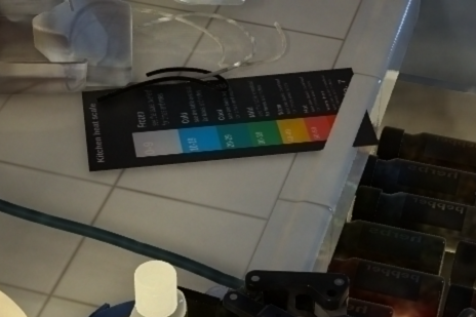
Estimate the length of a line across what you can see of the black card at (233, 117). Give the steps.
Real size ≈ 18.9 cm
Endpoints: (85, 131), (339, 108)
Size in the image = √((339 − 85)² + (131 − 108)²) = 255 px
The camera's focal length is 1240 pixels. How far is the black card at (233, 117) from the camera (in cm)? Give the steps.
Distance from the camera = focal length × real size ÷ size in the image = 1240 × 18.9 ÷ 255 = 91.9 cm
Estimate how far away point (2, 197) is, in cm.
85.0
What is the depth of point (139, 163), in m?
0.876
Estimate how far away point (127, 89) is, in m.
0.932
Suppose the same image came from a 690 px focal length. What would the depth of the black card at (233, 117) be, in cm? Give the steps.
Distance from the camera = focal length × real size ÷ size in the image = 690 × 18.9 ÷ 255 = 51.1 cm
